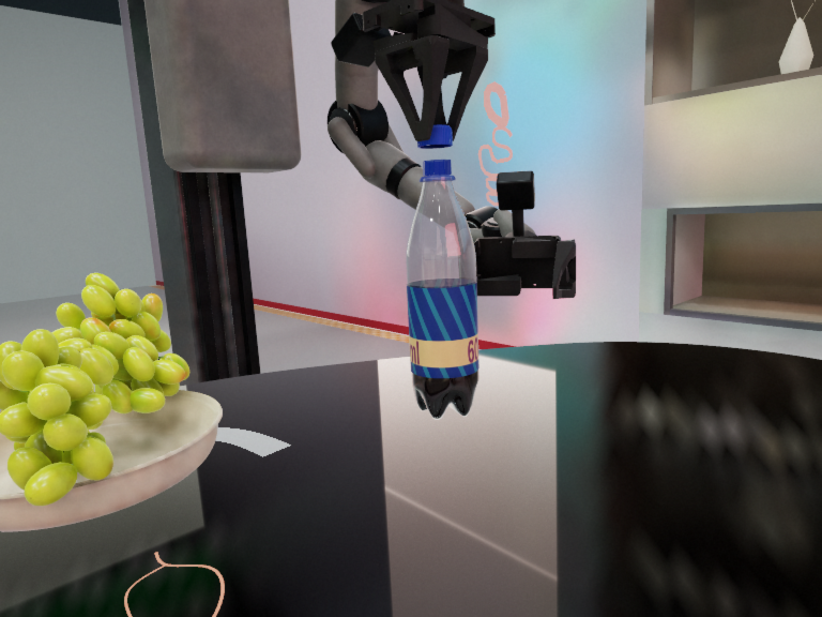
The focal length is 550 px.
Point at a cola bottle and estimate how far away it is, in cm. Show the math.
Location: (447, 229)
Opposite edges: (438, 159), (445, 411)
Size in the image = √((445 - 438)² + (411 - 159)²) = 252 px
Real size ≈ 22.0 cm
Depth = focal length · real size / size in the image = 550 · 22.0 / 252 = 48.0 cm
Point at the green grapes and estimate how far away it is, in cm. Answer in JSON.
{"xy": [57, 420], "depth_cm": 31.1}
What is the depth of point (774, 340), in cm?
145.3
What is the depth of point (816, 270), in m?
1.60
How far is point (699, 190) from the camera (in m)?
1.53
